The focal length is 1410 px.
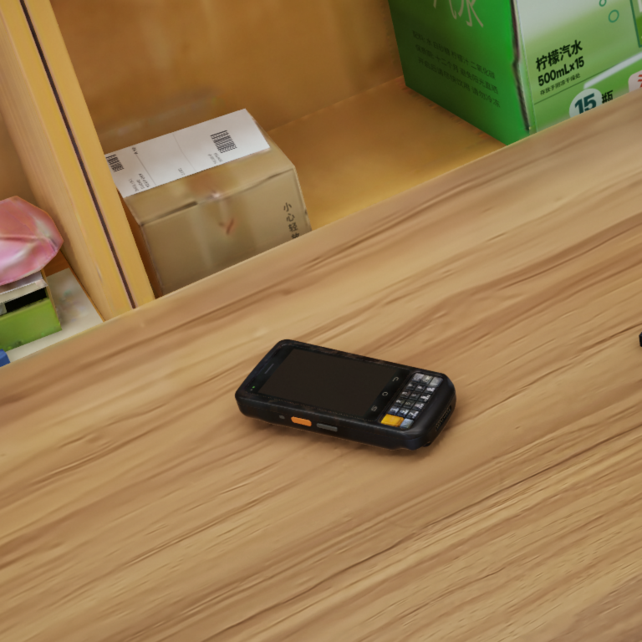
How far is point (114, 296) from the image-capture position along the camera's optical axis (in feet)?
3.89

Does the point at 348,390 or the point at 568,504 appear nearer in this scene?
the point at 568,504

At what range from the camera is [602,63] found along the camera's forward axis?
1315mm

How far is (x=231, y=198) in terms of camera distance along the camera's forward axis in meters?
1.22

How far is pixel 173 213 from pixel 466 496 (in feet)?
1.38

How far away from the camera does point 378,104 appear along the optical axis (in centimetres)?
150.3

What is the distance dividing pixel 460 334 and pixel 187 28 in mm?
529

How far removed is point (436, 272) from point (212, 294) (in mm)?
192

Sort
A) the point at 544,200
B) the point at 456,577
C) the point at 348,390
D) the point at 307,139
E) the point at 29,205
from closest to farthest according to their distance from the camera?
the point at 456,577, the point at 348,390, the point at 544,200, the point at 29,205, the point at 307,139

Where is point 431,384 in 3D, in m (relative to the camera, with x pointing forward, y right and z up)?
(0.978, 0.077, -0.044)

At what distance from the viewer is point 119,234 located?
1.16 metres

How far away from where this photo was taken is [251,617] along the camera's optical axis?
87.3 centimetres

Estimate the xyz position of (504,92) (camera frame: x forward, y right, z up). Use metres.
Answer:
(1.322, 0.172, 0.215)

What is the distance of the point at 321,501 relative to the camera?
94.4 centimetres

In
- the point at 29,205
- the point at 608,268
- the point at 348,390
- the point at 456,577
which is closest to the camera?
the point at 456,577

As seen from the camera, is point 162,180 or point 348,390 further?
point 162,180

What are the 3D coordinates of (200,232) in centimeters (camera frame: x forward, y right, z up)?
(122.6, -10.5, 7.7)

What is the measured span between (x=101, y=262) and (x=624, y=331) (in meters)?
0.43

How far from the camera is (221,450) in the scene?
3.325 ft

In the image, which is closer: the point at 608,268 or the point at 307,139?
the point at 608,268

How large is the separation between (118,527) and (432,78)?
2.203 feet

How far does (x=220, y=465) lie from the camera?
3.281 ft

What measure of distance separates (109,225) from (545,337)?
369 millimetres
